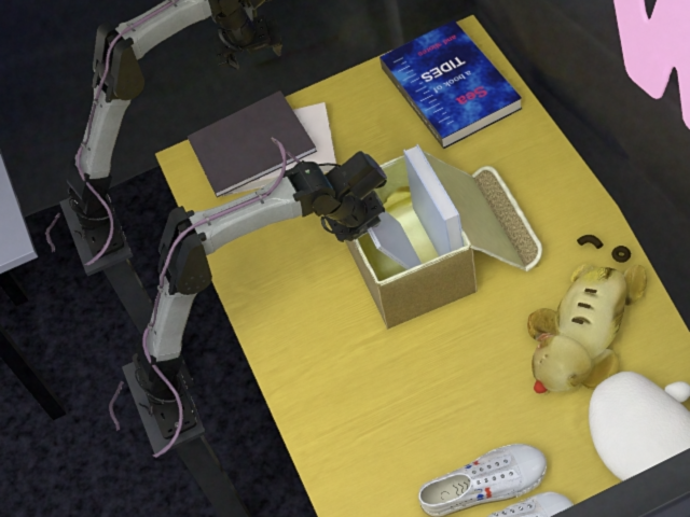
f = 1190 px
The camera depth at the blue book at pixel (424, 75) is 2.6 metres.
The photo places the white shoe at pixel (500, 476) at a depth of 2.1 metres.
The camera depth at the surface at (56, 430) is 3.2 metres.
